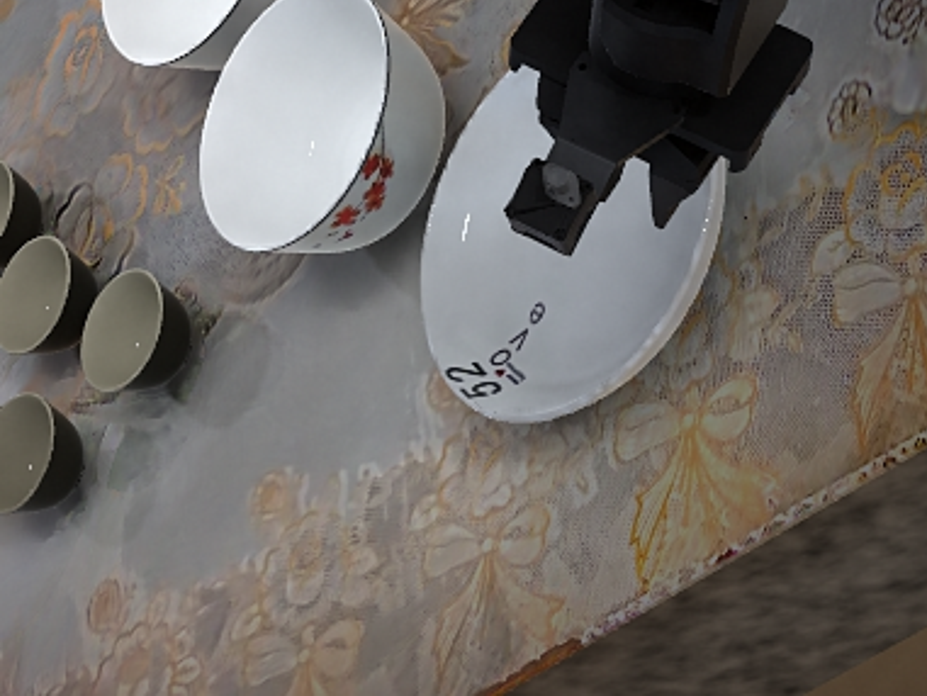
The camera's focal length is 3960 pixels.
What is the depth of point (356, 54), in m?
1.855
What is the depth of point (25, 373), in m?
2.014
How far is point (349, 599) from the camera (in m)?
1.772
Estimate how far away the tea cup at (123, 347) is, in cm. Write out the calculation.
Real size ~ 6.1 cm
Edge pixels: (90, 382), (174, 297)
Size in pixels = sqrt((174 - 90)**2 + (382 - 297)**2) = 120 px
Distance from the camera = focal length * real size / size in pixels = 3960 * 6.1 / 120 = 201.3 cm
